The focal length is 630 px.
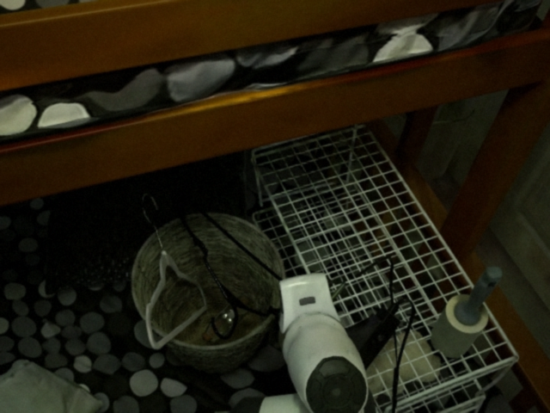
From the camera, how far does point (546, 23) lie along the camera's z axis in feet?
3.14

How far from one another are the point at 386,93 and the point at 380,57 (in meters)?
0.07

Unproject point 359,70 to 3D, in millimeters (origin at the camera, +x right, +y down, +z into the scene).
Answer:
(111, -178, 826)

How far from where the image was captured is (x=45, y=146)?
0.71 meters

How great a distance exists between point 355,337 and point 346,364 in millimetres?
176

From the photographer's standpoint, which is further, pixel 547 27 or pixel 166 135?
pixel 547 27

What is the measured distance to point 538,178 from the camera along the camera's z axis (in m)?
2.24

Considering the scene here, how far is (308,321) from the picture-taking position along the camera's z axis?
2.610 feet

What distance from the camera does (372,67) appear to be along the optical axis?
829 mm

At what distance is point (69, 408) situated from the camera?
3.907ft

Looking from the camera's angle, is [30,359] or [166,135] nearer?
[166,135]

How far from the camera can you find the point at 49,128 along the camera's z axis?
69.0cm

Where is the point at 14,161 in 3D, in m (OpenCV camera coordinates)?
(-0.295, -0.051, 0.708)

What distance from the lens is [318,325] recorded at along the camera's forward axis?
77.7 centimetres

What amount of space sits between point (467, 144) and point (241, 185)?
4.573 ft

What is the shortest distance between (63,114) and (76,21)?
0.384 feet

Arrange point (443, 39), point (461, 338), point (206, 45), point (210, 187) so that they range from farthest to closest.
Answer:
point (210, 187)
point (461, 338)
point (443, 39)
point (206, 45)
